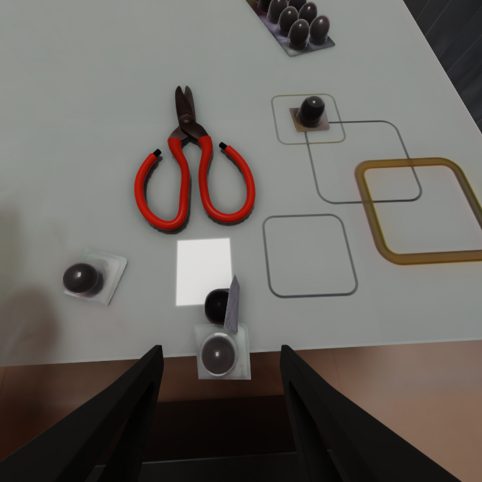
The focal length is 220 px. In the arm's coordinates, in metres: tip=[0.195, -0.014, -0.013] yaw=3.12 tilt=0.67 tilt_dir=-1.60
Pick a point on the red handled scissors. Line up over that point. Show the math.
Red handled scissors: at (187, 122)
Where the gripper would land: (222, 347)
Offset right in the picture: about -0.034 m
Offset up in the picture: about 0.201 m
Picture right, in the arm's axes = (cos(yaw), sin(yaw)) = (cos(3.12), sin(3.12)) = (-1.000, 0.022)
Picture up, in the arm's axes = (-sin(yaw), cos(yaw)) = (-0.022, -1.000)
Move = offset right * picture right + offset up * picture up = -0.034 * (-1.000, 0.022) + 0.201 * (-0.022, -1.000) = (0.030, -0.202) m
New position = tip + move = (0.195, -0.014) + (0.030, -0.202) = (0.225, -0.216) m
Distance to move = sqrt(0.030^2 + (-0.202)^2) = 0.204 m
Lined up already (within 0.02 m)? 0.204 >= 0.02, so no
